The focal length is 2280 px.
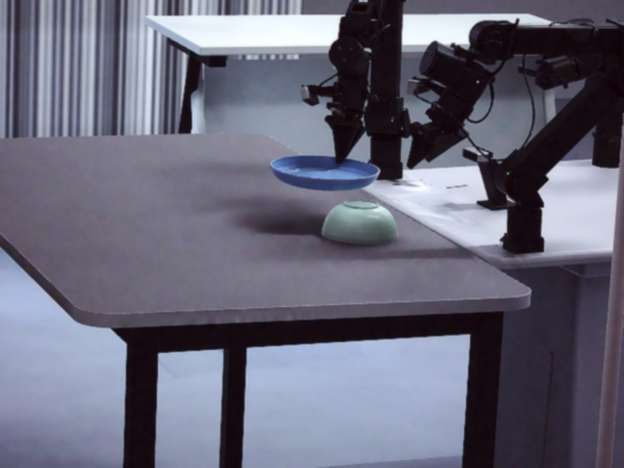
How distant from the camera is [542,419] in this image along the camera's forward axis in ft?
14.02

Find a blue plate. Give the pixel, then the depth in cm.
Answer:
(288,170), 411.7 cm

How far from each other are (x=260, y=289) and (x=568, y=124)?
64.5 centimetres

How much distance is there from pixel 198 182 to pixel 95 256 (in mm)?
644

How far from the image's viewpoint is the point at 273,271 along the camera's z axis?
12.204 feet

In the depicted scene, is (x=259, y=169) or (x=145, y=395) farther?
(x=259, y=169)

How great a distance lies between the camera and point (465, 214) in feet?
13.76

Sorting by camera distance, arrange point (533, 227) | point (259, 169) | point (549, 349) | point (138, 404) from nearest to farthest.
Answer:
1. point (138, 404)
2. point (533, 227)
3. point (549, 349)
4. point (259, 169)

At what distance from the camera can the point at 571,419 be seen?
4174 millimetres

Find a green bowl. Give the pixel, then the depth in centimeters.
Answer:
(343, 223), 394.3 centimeters

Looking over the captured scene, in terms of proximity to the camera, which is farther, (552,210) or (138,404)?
(552,210)

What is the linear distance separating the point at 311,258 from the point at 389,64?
704 millimetres

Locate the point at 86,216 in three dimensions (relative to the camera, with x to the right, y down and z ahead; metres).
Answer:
(-0.401, -0.030, 4.044)

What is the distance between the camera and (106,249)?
381.7 centimetres

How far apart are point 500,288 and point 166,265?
54.6cm

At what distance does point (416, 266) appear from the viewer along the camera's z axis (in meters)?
3.80

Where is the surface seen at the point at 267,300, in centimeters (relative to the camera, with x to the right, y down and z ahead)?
(-6.9, 10.4, 353.6)

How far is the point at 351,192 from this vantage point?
4351 mm

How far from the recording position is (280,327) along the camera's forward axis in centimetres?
353.8
